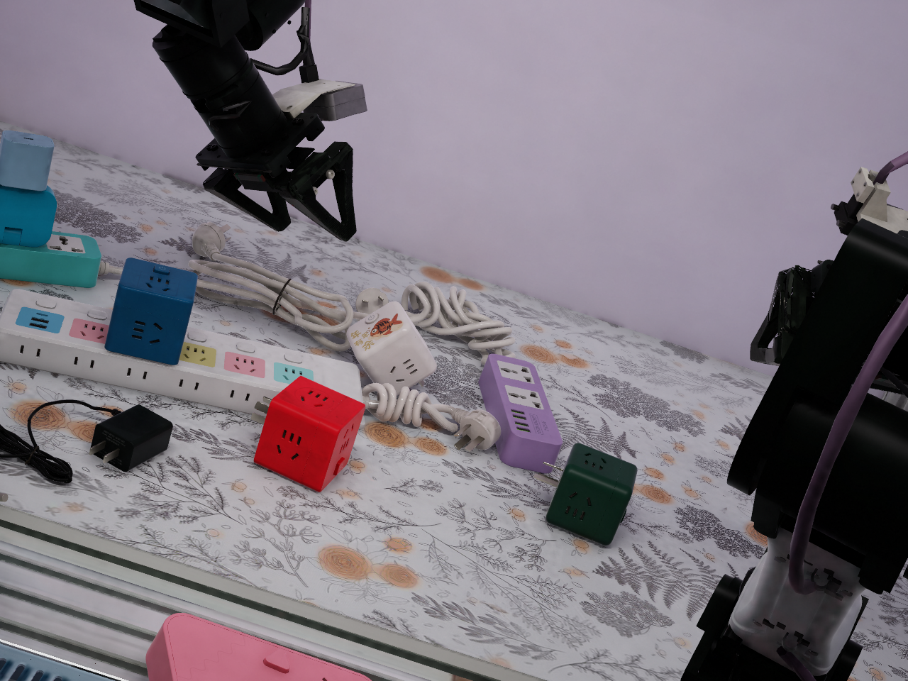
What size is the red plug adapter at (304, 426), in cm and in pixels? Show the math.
Actual size ≈ 7.9 cm
Edge pixels: (282, 475), (323, 385)
Size in the image = √((323 - 282)² + (475 - 385)²) = 99 px
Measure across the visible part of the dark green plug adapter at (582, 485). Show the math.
Actual size ≈ 7.2 cm
Edge pixels: (565, 529), (597, 449)
Size in the image = √((597 - 565)² + (529 - 449)²) = 86 px
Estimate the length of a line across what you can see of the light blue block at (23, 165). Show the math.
Actual size ≈ 4.8 cm
Edge pixels: (20, 188), (29, 133)
Size in the image = √((29 - 20)² + (188 - 133)²) = 56 px
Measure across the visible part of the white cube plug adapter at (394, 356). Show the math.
Actual size ≈ 7.6 cm
Edge pixels: (368, 315), (413, 385)
Size in the image = √((413 - 368)² + (385 - 315)²) = 83 px
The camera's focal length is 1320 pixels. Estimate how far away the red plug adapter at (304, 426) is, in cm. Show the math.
Depth = focal length · actual size / size in the image = 1320 · 7.9 / 99 = 105.3 cm
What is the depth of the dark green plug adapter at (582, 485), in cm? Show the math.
Depth = focal length · actual size / size in the image = 1320 · 7.2 / 86 = 110.5 cm
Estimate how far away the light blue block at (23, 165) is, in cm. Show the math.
Depth = focal length · actual size / size in the image = 1320 · 4.8 / 56 = 113.1 cm
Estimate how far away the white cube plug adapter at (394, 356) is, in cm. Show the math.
Depth = focal length · actual size / size in the image = 1320 · 7.6 / 83 = 120.9 cm
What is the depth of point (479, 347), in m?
1.317
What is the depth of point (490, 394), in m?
1.228
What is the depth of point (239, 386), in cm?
107.6
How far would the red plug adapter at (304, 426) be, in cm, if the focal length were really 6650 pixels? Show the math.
Depth = focal length · actual size / size in the image = 6650 · 7.9 / 99 = 530.7 cm
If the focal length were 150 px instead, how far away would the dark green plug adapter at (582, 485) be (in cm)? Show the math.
Depth = focal length · actual size / size in the image = 150 · 7.2 / 86 = 12.6 cm
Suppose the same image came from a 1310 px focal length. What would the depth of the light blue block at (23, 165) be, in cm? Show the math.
Depth = focal length · actual size / size in the image = 1310 · 4.8 / 56 = 112.3 cm
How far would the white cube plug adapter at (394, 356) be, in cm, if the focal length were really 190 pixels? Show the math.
Depth = focal length · actual size / size in the image = 190 · 7.6 / 83 = 17.4 cm
